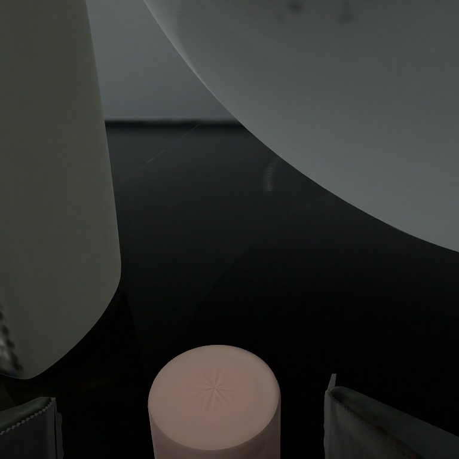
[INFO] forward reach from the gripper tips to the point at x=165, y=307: 0.056 m.
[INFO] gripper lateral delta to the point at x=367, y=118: 0.037 m to the right.
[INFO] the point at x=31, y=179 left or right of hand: Left.
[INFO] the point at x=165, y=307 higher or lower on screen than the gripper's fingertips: Higher.
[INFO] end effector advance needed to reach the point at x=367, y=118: 0.027 m.
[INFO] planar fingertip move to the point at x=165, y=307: 0.014 m to the left and 0.001 m up.
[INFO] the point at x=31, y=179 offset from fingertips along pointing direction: 0.023 m.
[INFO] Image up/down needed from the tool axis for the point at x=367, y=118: Up.
